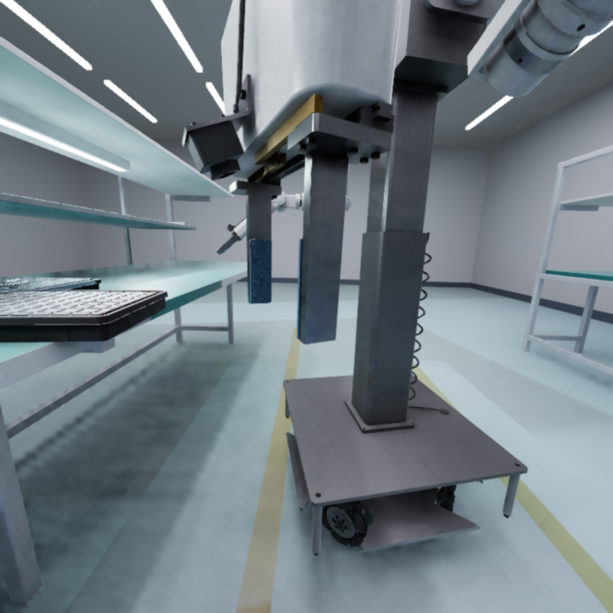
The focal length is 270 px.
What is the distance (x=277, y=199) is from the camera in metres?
1.11

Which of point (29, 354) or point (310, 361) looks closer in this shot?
point (29, 354)

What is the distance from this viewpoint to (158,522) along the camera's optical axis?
0.84 metres

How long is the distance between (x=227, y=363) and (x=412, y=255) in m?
1.59

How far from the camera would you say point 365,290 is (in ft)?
2.70

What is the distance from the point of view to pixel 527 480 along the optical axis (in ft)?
3.37

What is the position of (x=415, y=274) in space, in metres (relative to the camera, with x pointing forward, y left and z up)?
(0.758, -0.301, 0.087)

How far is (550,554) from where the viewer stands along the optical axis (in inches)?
30.61

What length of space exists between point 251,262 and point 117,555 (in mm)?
1000

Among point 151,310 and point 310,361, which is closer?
point 151,310

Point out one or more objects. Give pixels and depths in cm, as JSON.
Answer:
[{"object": "black tray", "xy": [40, 327], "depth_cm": 35.9}]

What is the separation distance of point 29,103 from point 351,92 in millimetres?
1126

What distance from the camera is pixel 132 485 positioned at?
0.96 metres

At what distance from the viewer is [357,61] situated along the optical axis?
0.322 ft

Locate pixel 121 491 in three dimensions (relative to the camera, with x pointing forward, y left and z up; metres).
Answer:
(0.941, 0.633, -0.633)

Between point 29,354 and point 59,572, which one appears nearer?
point 29,354

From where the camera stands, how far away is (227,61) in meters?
0.19

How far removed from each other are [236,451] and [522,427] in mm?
1356
